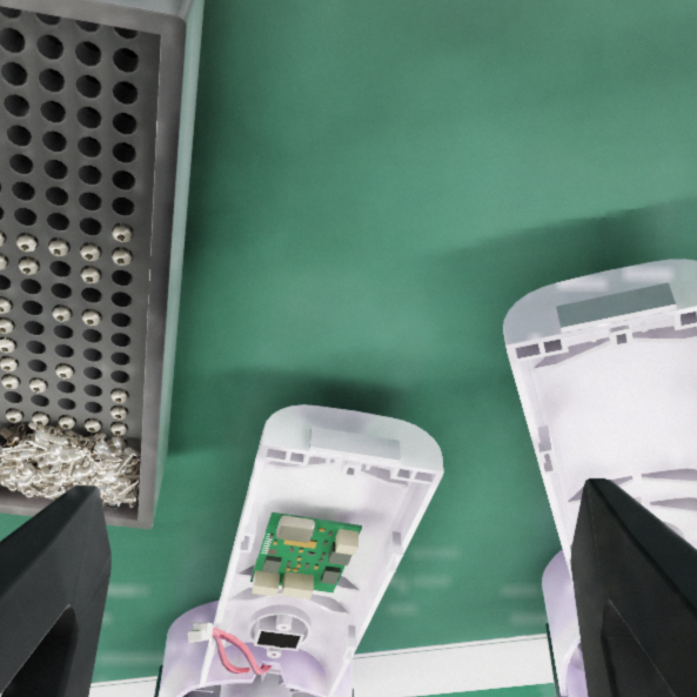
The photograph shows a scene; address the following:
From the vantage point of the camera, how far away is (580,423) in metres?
0.201

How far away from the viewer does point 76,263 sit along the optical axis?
17.4 centimetres

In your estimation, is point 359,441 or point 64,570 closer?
point 64,570

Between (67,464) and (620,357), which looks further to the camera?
(67,464)

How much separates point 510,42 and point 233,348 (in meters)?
0.093

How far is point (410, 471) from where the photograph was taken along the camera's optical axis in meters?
0.202

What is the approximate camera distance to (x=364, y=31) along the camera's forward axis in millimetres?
153

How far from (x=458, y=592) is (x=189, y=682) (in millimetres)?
88

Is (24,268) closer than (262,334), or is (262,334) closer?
(24,268)

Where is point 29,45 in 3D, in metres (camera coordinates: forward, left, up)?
(0.141, 0.050, 0.047)

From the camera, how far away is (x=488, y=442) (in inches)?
9.20

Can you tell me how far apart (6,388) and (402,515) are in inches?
3.82

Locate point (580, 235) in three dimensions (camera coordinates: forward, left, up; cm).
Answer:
(18.4, -4.7, 2.3)

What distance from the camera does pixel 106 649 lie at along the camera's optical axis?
32.1 cm

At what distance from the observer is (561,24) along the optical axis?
0.498 feet

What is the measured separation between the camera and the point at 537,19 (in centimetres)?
15.1

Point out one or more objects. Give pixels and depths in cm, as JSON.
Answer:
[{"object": "green circuit board", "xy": [319, 567], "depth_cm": 24.0}, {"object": "white rail", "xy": [401, 676], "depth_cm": 33.3}]

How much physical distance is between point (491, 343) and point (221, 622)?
10.9cm
